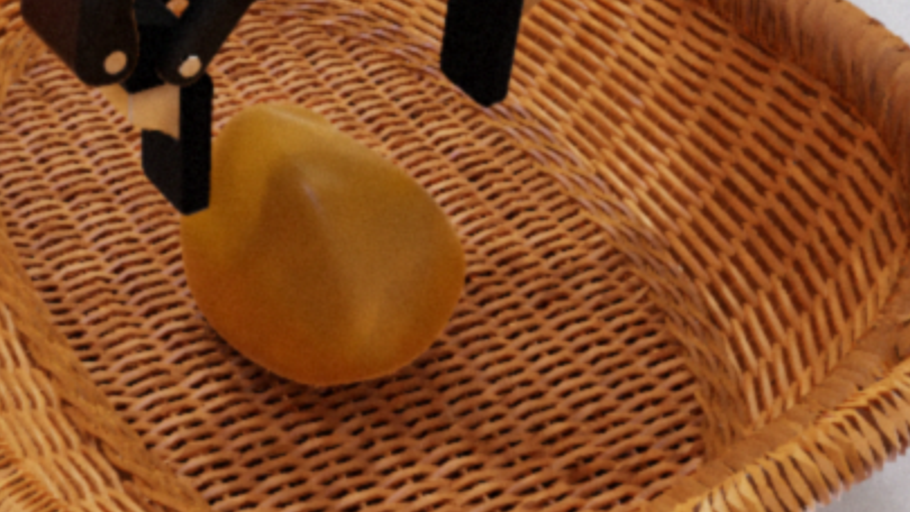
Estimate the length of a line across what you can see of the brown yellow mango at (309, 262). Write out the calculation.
Real size ≈ 6.2 cm
Endpoints: (247, 356), (381, 155)
Apparent size = √((381 − 247)² + (356 − 155)²) = 242 px
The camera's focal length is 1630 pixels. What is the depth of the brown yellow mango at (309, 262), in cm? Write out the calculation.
Depth = focal length × real size / apparent size = 1630 × 6.2 / 242 = 41.8 cm
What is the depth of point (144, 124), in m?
0.353
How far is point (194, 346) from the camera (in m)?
0.437
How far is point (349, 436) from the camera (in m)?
0.421
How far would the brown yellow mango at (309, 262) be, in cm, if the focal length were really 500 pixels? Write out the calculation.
Depth = focal length × real size / apparent size = 500 × 6.2 / 242 = 12.8 cm
